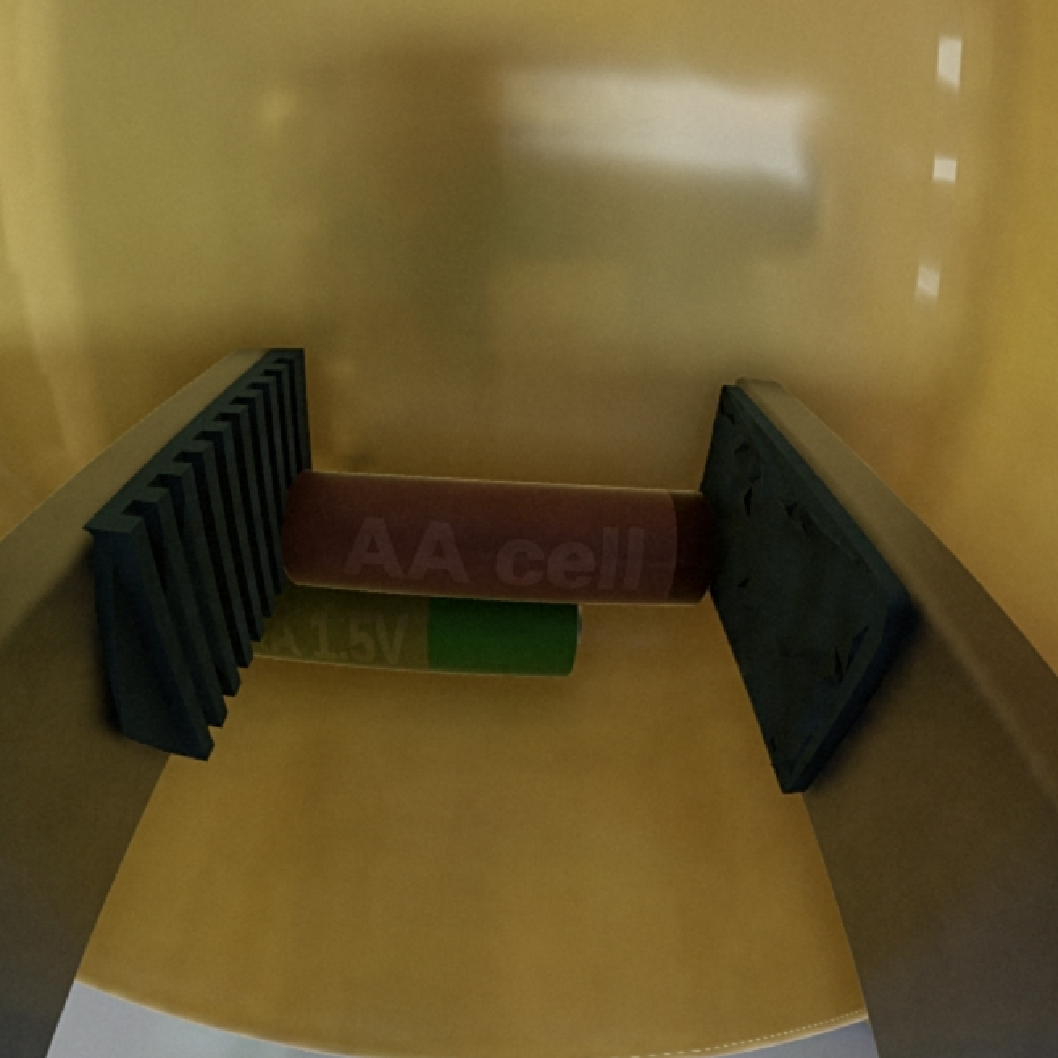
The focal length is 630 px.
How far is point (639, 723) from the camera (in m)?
0.077
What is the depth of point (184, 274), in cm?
6.8
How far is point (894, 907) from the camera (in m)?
0.029
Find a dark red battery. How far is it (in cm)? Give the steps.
Position in the image: (634, 558)
Endpoints: (280, 528), (715, 552)
Size in the image = √((715 - 280)² + (552 - 528)²) = 436 px
Real size ≈ 4.9 cm
Distance = focal length × real size / size in the image = 630 × 4.9 / 436 = 7.1 cm
